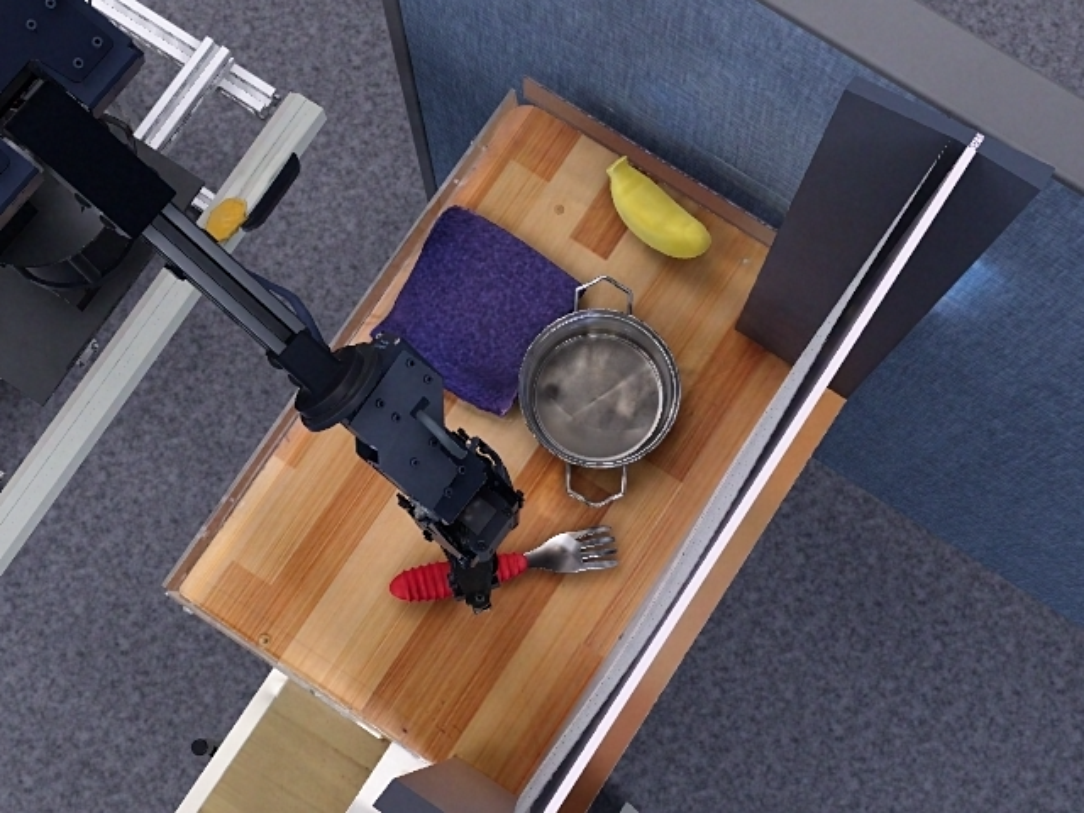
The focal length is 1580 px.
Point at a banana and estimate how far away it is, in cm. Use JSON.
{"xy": [661, 209], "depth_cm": 100.5}
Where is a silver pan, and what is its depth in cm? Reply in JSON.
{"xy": [607, 363], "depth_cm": 101.7}
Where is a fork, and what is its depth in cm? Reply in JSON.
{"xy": [569, 559], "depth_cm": 98.2}
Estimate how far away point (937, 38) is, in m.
0.811
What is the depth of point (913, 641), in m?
1.577
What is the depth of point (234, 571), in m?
0.993
